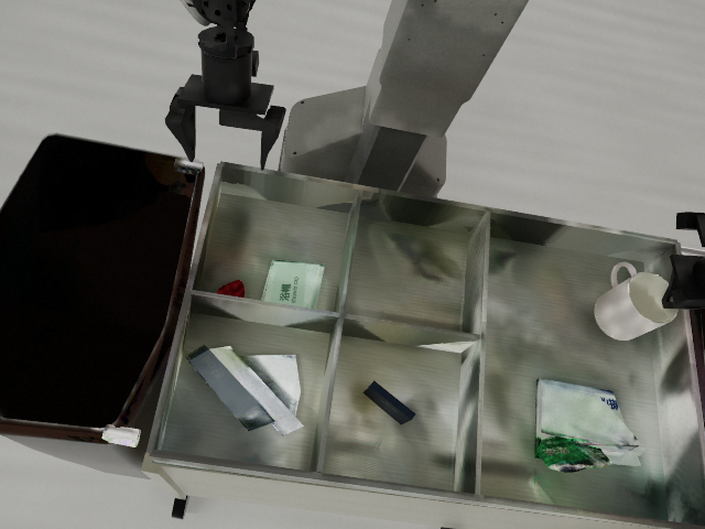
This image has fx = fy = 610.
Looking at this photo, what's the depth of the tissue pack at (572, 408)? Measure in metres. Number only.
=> 0.912
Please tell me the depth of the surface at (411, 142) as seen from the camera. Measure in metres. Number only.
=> 1.346
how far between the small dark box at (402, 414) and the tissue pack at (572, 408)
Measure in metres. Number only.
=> 0.264
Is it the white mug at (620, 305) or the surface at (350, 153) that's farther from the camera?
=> surface at (350, 153)
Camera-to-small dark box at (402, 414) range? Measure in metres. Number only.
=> 0.849
